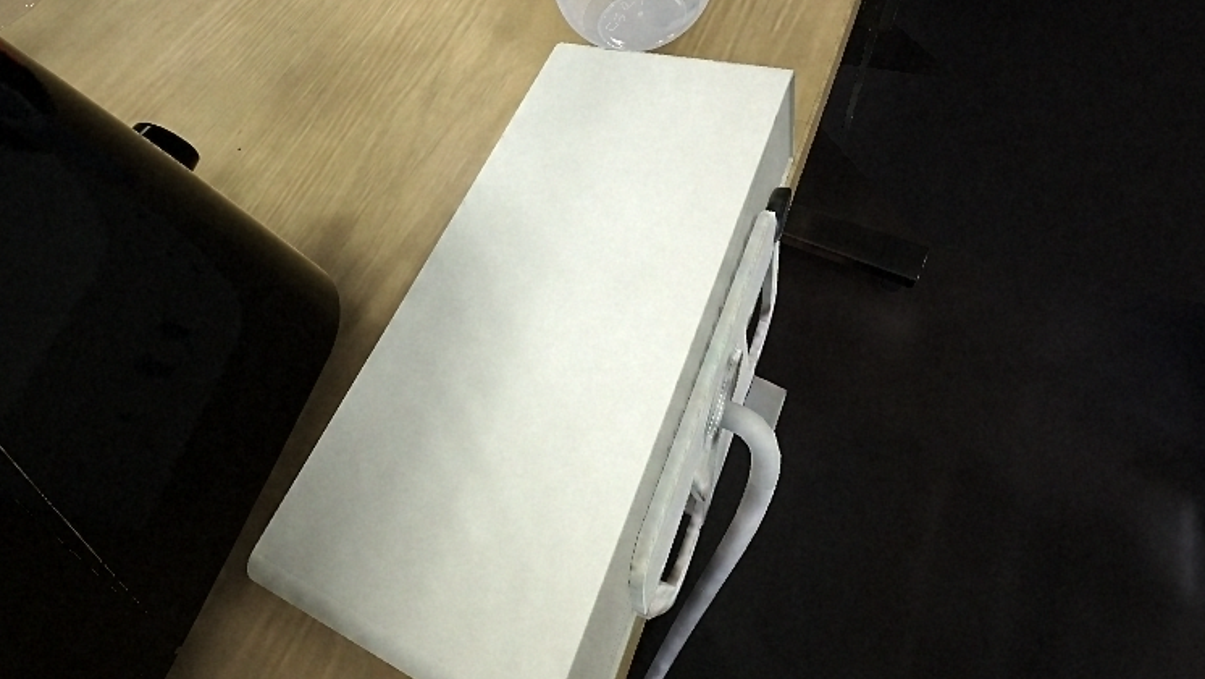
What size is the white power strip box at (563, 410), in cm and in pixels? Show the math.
Physical size ≈ 16.2 cm
Edges: (406, 674), (770, 67)
Apparent size = √((770 - 406)² + (674 - 67)²) = 708 px
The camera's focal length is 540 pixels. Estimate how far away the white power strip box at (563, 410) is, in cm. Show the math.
Depth = focal length · physical size / apparent size = 540 · 16.2 / 708 = 12.4 cm
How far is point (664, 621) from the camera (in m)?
0.795
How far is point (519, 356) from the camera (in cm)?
12.4
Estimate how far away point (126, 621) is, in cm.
13.7
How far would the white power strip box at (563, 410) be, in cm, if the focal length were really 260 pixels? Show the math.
Depth = focal length · physical size / apparent size = 260 · 16.2 / 708 = 5.9 cm
